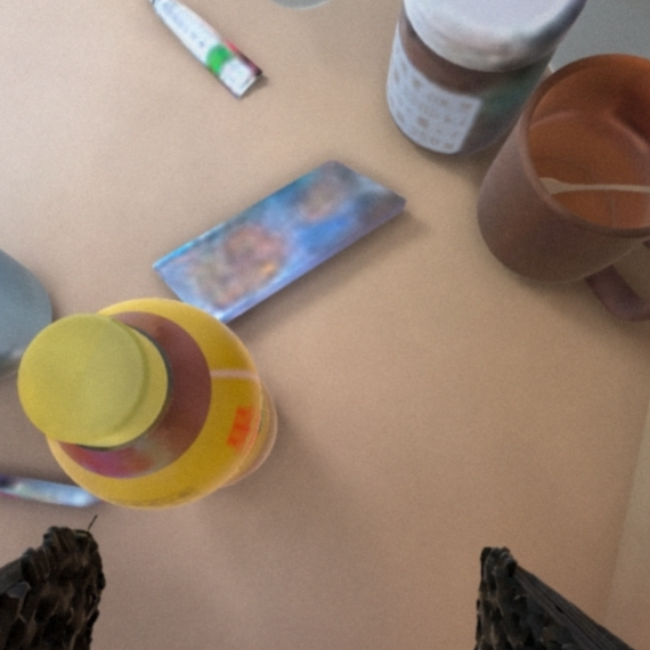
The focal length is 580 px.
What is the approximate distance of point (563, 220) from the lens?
268mm

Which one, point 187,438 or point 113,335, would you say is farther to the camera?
point 187,438

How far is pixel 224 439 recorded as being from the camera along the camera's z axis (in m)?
0.167

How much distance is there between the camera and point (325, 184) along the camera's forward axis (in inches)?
13.74

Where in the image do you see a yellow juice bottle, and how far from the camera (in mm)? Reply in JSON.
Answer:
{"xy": [220, 424], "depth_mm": 164}

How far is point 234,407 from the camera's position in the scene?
0.169 metres

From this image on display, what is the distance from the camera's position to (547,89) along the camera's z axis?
0.280m

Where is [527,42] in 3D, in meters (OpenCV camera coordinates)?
(0.090, -0.126, 0.268)

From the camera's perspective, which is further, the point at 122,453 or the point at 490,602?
the point at 122,453

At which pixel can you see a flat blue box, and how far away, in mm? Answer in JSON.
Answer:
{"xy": [287, 217], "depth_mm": 344}

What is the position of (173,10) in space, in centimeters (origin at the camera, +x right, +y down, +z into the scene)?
(-9.8, -20.2, 37.8)

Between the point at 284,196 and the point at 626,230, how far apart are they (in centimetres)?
18.1

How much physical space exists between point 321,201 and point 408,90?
0.251ft

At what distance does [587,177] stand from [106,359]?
0.330m

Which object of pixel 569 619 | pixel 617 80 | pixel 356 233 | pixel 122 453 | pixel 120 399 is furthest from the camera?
pixel 356 233

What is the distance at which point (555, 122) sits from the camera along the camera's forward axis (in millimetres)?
330

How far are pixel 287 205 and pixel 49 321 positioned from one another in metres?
0.158

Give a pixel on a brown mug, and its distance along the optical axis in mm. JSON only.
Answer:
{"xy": [561, 124], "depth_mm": 334}

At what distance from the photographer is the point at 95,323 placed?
0.129 metres

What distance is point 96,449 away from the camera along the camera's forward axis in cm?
14.0
